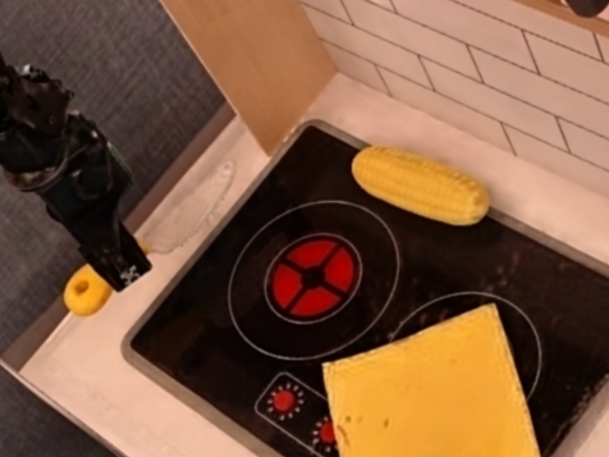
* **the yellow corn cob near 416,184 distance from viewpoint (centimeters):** 86.3
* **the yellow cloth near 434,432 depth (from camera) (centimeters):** 80.6
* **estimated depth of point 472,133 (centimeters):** 90.9
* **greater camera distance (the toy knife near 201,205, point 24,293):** point 24,293
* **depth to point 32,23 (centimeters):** 93.7
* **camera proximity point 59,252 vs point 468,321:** point 468,321
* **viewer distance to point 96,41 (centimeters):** 98.2
